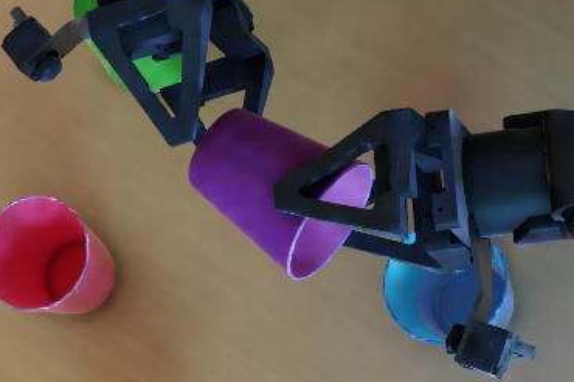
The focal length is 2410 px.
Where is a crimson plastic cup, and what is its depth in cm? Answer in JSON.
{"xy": [42, 256], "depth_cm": 163.5}
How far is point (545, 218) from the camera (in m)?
1.287
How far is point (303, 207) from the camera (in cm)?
130.5
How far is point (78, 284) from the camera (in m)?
1.545
